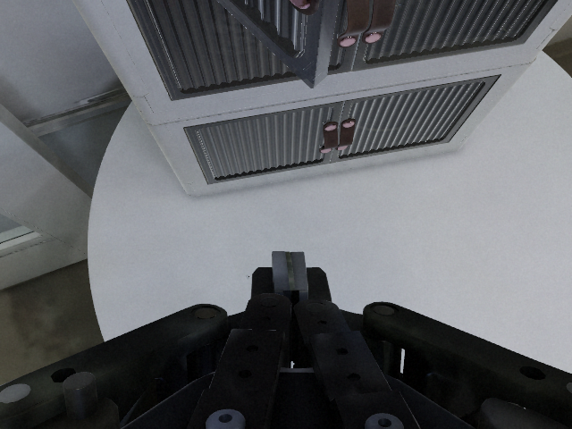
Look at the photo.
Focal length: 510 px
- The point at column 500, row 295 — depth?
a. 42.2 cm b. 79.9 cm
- b
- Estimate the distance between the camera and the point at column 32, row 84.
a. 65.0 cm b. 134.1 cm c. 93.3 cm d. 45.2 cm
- c
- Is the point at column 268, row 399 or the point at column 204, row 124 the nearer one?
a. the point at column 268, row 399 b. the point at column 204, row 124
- a
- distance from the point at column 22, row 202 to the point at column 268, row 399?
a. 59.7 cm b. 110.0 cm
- b
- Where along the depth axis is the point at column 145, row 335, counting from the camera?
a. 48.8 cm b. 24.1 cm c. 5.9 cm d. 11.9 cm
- d
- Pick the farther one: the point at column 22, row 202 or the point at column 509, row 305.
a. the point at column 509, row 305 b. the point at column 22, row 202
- b
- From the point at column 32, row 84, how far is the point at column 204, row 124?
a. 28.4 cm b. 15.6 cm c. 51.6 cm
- c
